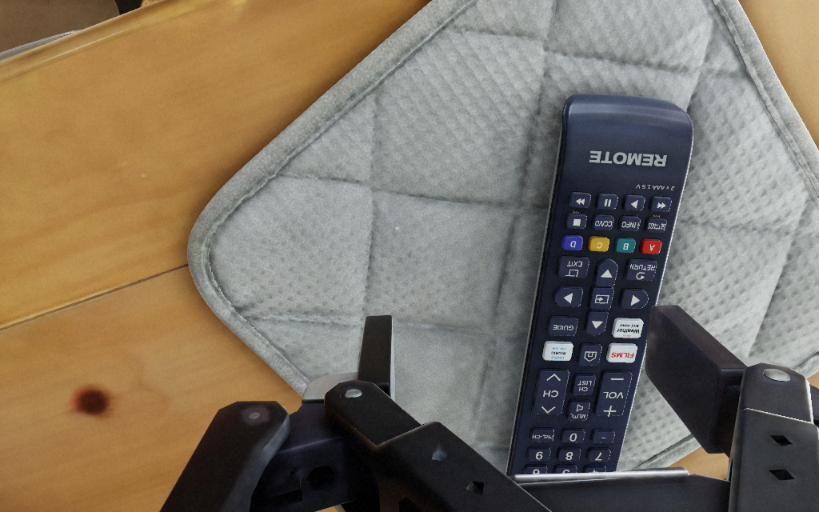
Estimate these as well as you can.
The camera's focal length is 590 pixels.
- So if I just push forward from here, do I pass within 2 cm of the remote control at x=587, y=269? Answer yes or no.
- no
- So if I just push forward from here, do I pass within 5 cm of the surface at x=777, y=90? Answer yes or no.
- no
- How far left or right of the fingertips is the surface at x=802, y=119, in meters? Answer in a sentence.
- Compared with the fingertips, the surface at x=802, y=119 sits off to the side by 0.115 m right.
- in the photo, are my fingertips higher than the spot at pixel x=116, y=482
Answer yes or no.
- Yes.
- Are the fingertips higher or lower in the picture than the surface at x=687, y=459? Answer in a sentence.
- The fingertips are higher in the picture.
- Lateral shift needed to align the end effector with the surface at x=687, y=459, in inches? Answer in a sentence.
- The arm's lateral step to align the jaws with the surface at x=687, y=459 is 3.8 in right.
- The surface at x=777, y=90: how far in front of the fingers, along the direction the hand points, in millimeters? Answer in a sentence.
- The forward offset of the surface at x=777, y=90 from the gripper's fingertips along the gripper's axis is 52 mm.
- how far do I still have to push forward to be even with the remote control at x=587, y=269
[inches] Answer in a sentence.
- Along the tool axis, the remote control at x=587, y=269 sits beyond the tool tip by 1.3 in.
